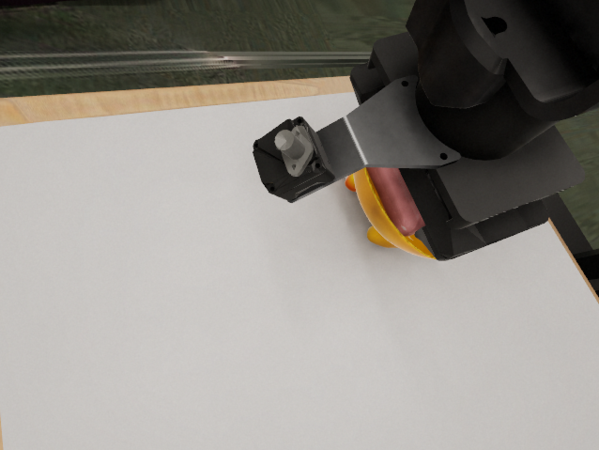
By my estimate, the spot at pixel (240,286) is 0.22m from the camera.
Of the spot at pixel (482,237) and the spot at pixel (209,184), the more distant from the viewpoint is the spot at pixel (209,184).
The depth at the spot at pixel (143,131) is 0.24m.
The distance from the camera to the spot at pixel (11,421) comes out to 0.17m.
